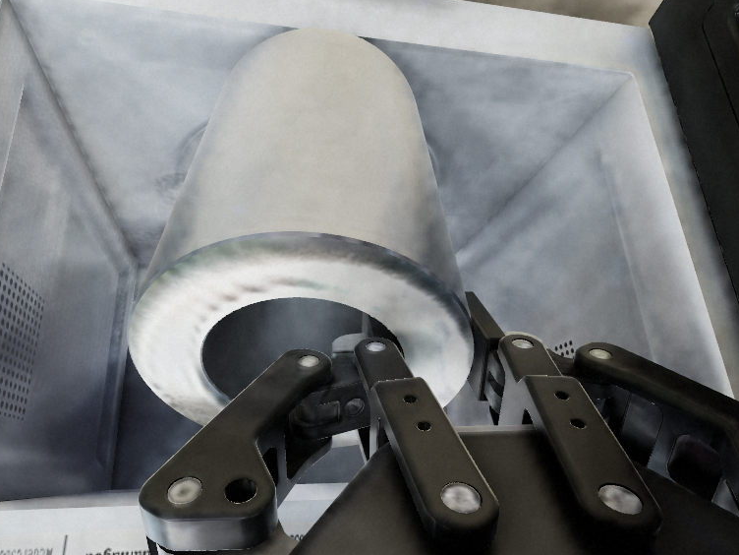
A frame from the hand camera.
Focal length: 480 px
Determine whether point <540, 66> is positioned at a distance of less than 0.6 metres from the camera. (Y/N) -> Y
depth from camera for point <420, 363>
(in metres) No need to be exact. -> 0.15 metres
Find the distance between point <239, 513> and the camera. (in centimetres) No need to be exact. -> 8 centimetres
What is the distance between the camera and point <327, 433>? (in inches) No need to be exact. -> 5 inches
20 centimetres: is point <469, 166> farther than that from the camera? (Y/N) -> Y
